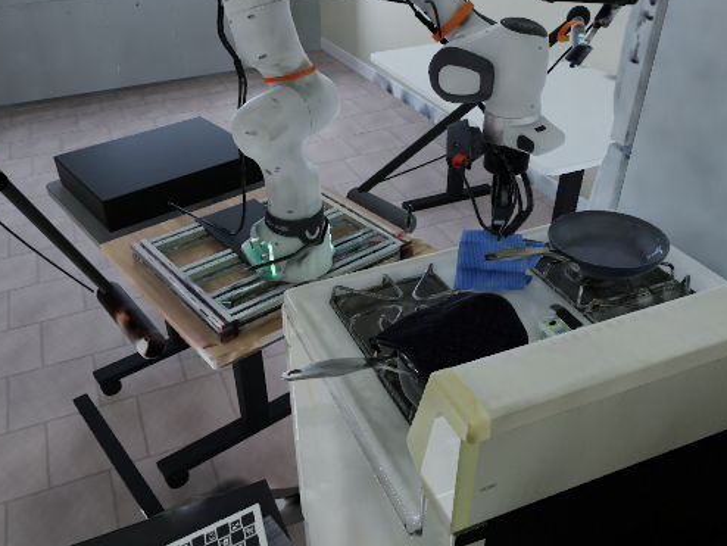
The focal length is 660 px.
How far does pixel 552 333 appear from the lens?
1087 mm

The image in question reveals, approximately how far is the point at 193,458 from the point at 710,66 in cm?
160.7

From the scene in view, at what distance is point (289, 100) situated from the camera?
1.20 metres

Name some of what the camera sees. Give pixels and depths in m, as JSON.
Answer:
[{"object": "tall flat panel", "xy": [632, 71], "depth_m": 1.389}, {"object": "black saucepan", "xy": [337, 365], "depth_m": 0.853}, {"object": "grey frying pan", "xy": [630, 250], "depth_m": 1.266}]

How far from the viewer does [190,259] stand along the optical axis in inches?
60.73

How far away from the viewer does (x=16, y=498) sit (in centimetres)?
191.9

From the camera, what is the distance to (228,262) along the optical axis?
147.1 cm

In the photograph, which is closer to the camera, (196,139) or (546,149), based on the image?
(546,149)

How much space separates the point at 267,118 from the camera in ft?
3.80

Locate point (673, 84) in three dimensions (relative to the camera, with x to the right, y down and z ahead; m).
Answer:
(0.583, -0.354, 1.303)

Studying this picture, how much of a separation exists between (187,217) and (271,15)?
0.71 m

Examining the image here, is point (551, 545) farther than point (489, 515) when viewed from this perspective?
Yes

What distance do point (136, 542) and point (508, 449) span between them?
63.2 centimetres

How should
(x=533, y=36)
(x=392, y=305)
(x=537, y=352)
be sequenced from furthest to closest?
(x=392, y=305)
(x=533, y=36)
(x=537, y=352)

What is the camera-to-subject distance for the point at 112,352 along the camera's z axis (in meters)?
2.48

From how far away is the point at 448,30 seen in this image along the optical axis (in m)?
1.14

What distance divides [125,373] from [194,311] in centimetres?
107.0

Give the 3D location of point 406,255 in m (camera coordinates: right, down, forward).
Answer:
(0.098, -0.039, 1.533)
